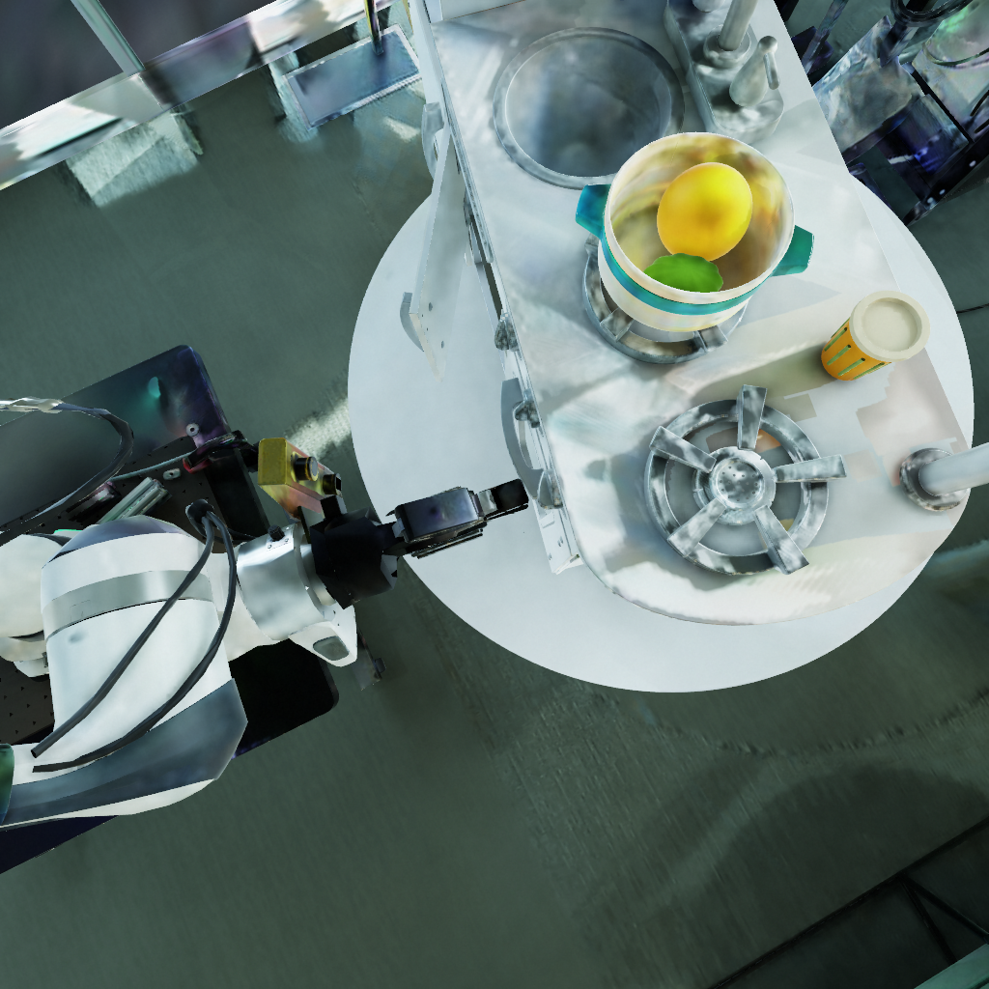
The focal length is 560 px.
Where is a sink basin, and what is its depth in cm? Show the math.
Location: (555, 126)
Edges: (511, 158), (656, 50)
Span in the image = sqrt((656 - 511)^2 + (158 - 50)^2) = 181 px
Physical span ≈ 16.5 cm
Depth = focal length * physical span / span in the image = 560 * 16.5 / 181 = 51.0 cm
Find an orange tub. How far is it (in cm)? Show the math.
Location: (849, 356)
Edges: (831, 337), (866, 374)
Span in the image = sqrt((866 - 831)^2 + (374 - 337)^2) = 51 px
Physical span ≈ 3.7 cm
Depth = focal length * physical span / span in the image = 560 * 3.7 / 51 = 40.6 cm
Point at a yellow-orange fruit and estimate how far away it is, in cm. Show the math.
Location: (710, 191)
Edges: (659, 202), (750, 219)
Span in the image = sqrt((750 - 659)^2 + (219 - 202)^2) = 93 px
Physical span ≈ 6.2 cm
Depth = focal length * physical span / span in the image = 560 * 6.2 / 93 = 37.3 cm
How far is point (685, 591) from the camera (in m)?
0.407
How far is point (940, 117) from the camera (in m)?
1.499
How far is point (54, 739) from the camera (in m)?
0.285
